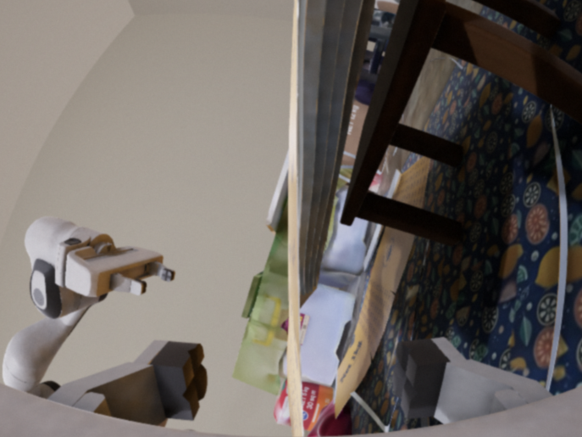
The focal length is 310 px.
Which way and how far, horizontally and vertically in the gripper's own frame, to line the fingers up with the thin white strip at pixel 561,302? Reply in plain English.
To line the gripper up with the thin white strip at pixel 561,302 in its own frame, it should move 0.217 m right and 0.026 m down.

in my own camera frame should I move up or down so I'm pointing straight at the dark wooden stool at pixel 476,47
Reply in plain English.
In this camera frame, the fingers aim at the dark wooden stool at pixel 476,47 once they move up.

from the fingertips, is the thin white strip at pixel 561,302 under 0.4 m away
Yep.

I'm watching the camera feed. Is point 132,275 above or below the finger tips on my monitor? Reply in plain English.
In the photo, point 132,275 is above the finger tips.

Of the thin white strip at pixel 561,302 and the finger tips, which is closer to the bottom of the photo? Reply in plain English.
The finger tips are nearer the bottom of the photo than the thin white strip at pixel 561,302.

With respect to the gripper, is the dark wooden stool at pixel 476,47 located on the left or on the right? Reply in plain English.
The side of the gripper that the dark wooden stool at pixel 476,47 is on is the right.

